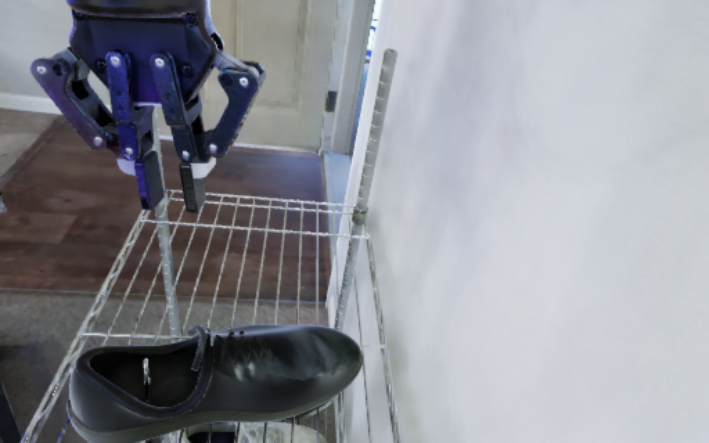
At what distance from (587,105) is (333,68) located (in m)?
1.794

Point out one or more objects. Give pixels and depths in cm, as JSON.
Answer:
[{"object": "black shoe", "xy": [249, 366], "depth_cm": 48.2}, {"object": "wire shoe rack", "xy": [384, 86], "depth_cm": 73.0}]

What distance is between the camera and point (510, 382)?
14.62 inches

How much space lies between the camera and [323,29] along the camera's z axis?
5.940 feet

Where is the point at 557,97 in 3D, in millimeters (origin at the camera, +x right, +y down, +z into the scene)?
(150, -92, 335)

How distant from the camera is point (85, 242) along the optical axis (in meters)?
1.512

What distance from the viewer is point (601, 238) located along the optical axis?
0.279 meters

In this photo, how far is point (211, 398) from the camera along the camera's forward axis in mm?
478

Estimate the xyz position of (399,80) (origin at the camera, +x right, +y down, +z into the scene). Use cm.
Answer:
(7.9, -24.7, 79.3)

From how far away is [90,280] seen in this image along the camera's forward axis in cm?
139.1

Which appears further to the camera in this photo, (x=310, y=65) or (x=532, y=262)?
(x=310, y=65)

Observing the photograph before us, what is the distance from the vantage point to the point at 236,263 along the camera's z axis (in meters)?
1.548

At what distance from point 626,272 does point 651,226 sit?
0.100ft

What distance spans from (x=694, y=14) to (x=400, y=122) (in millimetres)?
555

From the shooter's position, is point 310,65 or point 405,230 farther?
point 310,65

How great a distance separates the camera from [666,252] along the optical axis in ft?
0.762

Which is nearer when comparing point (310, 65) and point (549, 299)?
point (549, 299)

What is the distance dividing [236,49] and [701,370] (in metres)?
1.904
